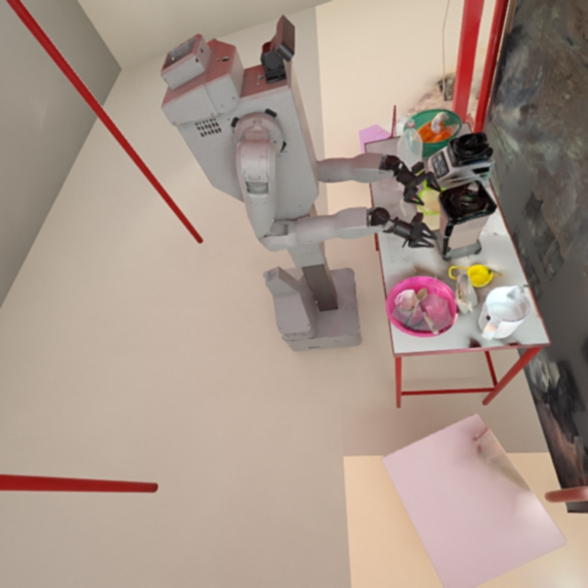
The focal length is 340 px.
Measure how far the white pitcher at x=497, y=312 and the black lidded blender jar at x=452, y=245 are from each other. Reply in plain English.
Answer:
The Euclidean distance from the white pitcher at x=497, y=312 to the black lidded blender jar at x=452, y=245 measures 0.31 m.
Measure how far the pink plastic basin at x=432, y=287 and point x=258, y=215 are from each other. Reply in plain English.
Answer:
The Euclidean distance from the pink plastic basin at x=432, y=287 to point x=258, y=215 measures 0.69 m.
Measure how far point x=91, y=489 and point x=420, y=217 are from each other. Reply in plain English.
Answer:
The Euclidean distance from point x=91, y=489 to point x=420, y=217 measures 1.95 m.
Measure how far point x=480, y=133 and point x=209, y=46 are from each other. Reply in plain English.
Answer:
The Euclidean distance from point x=480, y=133 to point x=209, y=46 measures 1.12 m.
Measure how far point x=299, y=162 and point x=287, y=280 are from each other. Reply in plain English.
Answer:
The Euclidean distance from point x=299, y=162 to point x=287, y=280 measures 0.88 m.
